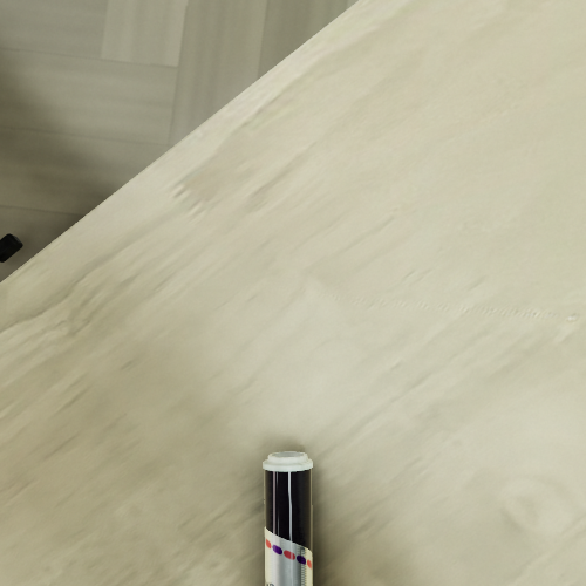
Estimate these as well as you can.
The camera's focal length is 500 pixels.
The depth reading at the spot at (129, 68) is 0.964 m.
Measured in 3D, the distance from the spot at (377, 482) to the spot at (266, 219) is 0.099 m.
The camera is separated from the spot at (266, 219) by 0.181 m.
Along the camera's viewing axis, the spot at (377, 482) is 0.164 m out.
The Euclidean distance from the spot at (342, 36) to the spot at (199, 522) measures 0.177 m.
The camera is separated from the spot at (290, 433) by 0.168 m.
